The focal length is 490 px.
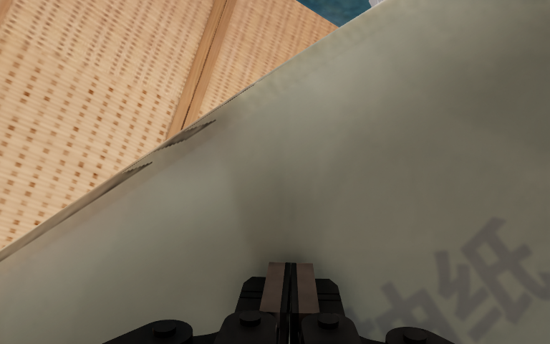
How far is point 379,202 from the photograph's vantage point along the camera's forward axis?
0.159 metres

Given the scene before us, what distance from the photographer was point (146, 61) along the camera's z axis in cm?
119.7

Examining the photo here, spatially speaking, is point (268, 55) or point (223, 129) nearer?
point (223, 129)

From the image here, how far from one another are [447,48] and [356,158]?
4.9 centimetres

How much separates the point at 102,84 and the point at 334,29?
0.829 meters

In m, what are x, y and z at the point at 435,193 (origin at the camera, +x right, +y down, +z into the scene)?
(0.051, 0.007, 0.157)

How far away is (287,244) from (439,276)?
0.158ft

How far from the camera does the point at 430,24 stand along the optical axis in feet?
0.558

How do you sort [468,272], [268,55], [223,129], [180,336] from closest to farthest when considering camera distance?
1. [180,336]
2. [468,272]
3. [223,129]
4. [268,55]

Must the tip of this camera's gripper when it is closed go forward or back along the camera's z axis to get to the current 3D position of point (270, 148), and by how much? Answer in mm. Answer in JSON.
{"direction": "forward", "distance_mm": 18}

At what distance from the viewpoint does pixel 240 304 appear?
131 mm

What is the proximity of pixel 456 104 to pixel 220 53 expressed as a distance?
1231mm

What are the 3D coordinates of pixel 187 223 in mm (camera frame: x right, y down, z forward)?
(-30, 17, 167)

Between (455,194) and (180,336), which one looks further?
(455,194)

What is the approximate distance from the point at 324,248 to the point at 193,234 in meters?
0.044

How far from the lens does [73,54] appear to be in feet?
3.524

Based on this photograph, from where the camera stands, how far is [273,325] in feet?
0.361

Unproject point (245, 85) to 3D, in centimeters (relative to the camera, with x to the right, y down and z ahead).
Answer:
(-8.1, -24.2, 138.6)

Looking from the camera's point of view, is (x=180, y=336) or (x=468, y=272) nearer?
(x=180, y=336)

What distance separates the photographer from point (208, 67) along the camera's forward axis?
4.274ft

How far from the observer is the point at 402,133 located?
0.162 meters

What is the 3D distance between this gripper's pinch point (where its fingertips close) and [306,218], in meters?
0.027

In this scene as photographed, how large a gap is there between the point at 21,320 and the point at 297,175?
0.107 m

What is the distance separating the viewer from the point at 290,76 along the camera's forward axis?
0.566 ft

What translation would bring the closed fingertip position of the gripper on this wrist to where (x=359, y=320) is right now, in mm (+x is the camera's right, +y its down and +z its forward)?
(21, 7, 3)

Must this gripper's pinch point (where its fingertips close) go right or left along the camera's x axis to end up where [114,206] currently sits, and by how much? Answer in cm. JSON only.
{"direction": "left", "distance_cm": 6.1}

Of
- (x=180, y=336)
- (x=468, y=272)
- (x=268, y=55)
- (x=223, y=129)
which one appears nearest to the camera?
(x=180, y=336)
